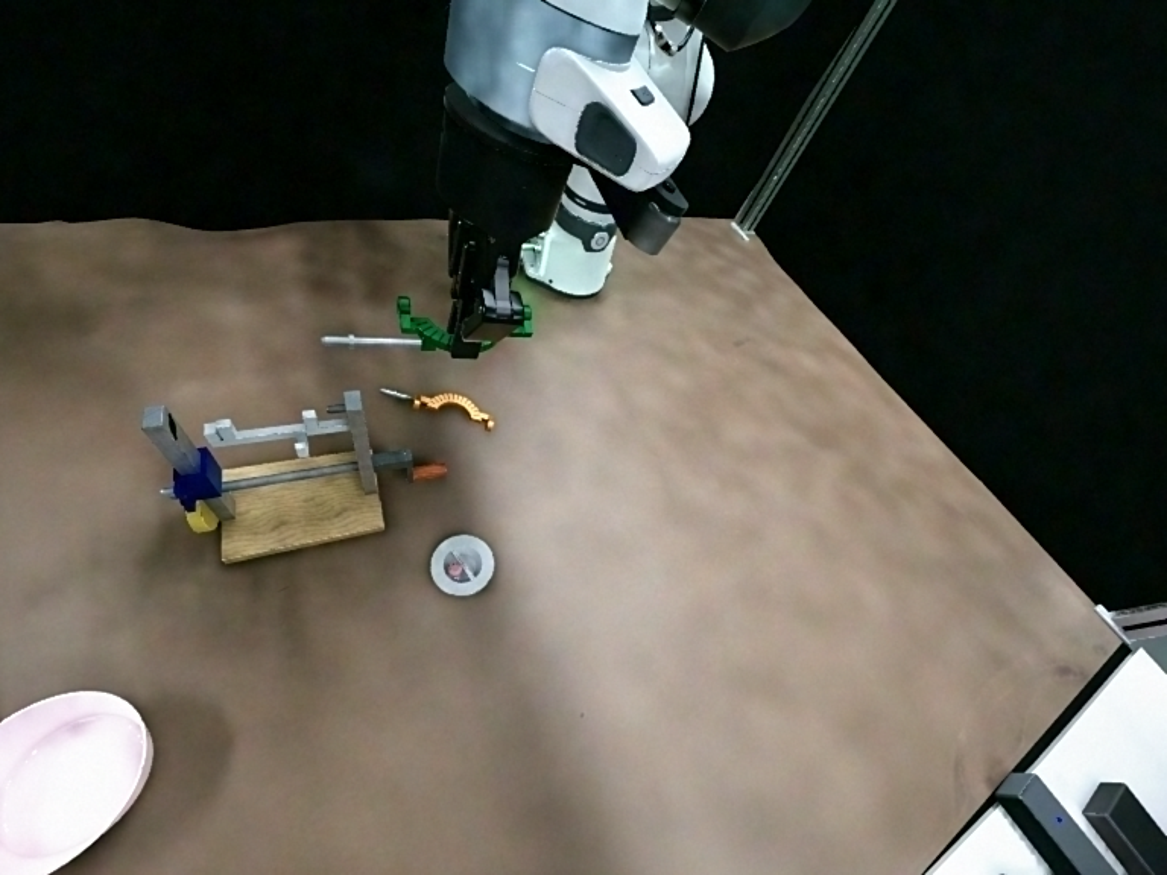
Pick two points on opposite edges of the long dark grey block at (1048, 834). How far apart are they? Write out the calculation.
True size ≈ 5.9 cm
Edges: (1034, 847), (1071, 817)
Apparent size = √((1071 - 1034)² + (847 - 817)²) = 48 px
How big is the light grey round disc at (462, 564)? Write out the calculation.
True size ≈ 7.3 cm
Edges: (440, 587), (484, 543)
Apparent size = √((484 - 440)² + (587 - 543)²) = 62 px
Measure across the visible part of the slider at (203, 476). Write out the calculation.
True size ≈ 4.8 cm
Edges: (178, 498), (218, 465)
Apparent size = √((218 - 178)² + (498 - 465)²) = 52 px
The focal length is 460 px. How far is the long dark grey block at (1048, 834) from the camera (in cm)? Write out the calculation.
Depth = focal length × true size / apparent size = 460 × 5.9 / 48 = 56.5 cm
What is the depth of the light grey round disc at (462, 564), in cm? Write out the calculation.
Depth = focal length × true size / apparent size = 460 × 7.3 / 62 = 54.2 cm
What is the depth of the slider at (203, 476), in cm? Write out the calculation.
Depth = focal length × true size / apparent size = 460 × 4.8 / 52 = 42.5 cm
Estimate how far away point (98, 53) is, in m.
0.567
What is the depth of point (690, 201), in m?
1.182
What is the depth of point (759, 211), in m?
1.219
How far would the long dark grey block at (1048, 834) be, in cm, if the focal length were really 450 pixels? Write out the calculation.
Depth = focal length × true size / apparent size = 450 × 5.9 / 48 = 55.3 cm
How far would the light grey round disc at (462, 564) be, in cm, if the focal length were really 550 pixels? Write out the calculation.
Depth = focal length × true size / apparent size = 550 × 7.3 / 62 = 64.8 cm
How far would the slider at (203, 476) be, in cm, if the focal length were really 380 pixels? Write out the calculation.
Depth = focal length × true size / apparent size = 380 × 4.8 / 52 = 35.1 cm
